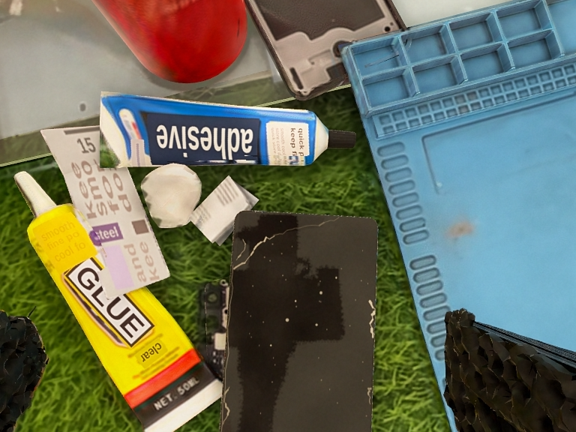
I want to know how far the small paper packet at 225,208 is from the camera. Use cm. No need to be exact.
20
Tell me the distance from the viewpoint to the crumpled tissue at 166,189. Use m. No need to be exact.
0.19
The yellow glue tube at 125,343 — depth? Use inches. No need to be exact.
7
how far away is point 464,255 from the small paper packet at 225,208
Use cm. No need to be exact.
13
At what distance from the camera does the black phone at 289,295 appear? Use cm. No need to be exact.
18
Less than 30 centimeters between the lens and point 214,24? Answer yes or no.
Yes
